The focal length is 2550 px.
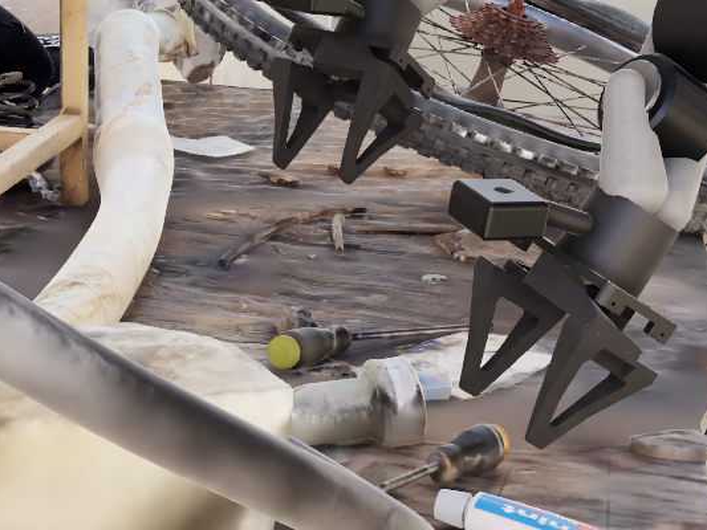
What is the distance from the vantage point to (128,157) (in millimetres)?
2145

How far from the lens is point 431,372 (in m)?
1.81

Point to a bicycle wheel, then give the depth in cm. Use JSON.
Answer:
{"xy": [506, 33], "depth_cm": 253.5}

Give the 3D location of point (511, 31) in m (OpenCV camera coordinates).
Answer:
(0.157, -0.232, 2.530)

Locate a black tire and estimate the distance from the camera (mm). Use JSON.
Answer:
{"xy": [76, 369], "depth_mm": 1029}

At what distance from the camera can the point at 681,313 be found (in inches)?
82.43

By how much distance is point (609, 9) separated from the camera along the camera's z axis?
2.83m

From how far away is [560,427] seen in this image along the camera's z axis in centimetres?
144.6

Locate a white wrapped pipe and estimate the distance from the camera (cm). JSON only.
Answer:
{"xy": [96, 285], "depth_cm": 181.4}

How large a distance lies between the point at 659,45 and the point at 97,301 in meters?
0.50

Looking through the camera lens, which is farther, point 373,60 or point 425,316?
point 425,316

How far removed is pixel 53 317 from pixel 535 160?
126.6 cm

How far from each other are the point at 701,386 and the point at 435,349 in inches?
7.84

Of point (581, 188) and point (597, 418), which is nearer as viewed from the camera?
point (597, 418)

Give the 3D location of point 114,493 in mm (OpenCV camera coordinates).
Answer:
(-116, 111, 1235)

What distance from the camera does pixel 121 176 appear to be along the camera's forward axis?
82.92 inches

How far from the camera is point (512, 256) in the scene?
2205 millimetres

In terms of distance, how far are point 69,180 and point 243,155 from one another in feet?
1.07

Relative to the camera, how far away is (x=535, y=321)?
4.969 feet

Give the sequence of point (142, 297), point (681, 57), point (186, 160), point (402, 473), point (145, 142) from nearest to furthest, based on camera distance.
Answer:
point (681, 57) → point (402, 473) → point (142, 297) → point (145, 142) → point (186, 160)

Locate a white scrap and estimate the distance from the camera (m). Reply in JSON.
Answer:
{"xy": [235, 146], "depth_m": 2.590}
